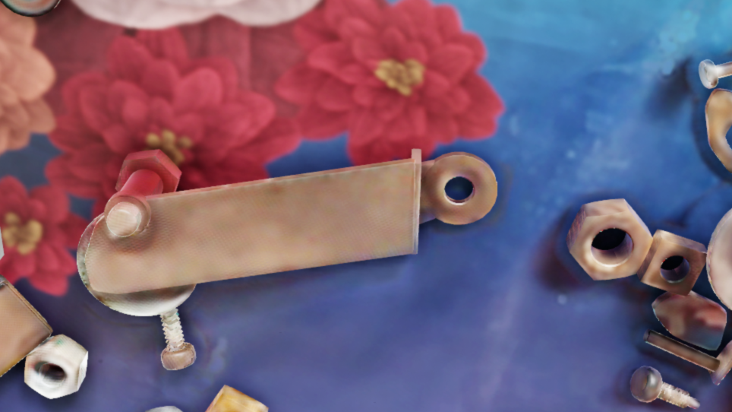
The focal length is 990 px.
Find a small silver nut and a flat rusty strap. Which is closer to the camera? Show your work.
Small silver nut: pixel (67, 369), depth ~ 24.5 cm
Flat rusty strap: pixel (138, 253), depth ~ 22.0 cm
Depths: 22.0 < 24.5
Closer: flat rusty strap
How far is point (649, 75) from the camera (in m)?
0.225
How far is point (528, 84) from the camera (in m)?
0.226
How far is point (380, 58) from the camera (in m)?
0.224
